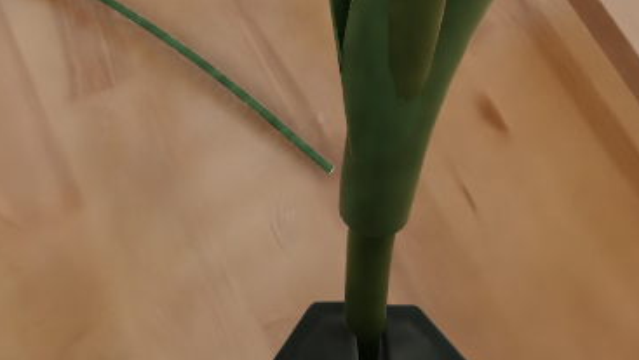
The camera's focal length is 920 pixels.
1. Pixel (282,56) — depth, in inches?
Estimated at 16.0in.
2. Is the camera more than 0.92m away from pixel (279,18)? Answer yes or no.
No.
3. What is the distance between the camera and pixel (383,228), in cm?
Roughly 7.0cm from the viewpoint.
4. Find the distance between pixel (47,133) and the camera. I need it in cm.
39.2cm.
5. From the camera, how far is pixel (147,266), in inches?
Maybe 14.5in.
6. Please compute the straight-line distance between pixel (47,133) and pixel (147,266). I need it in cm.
Just about 7.6cm.
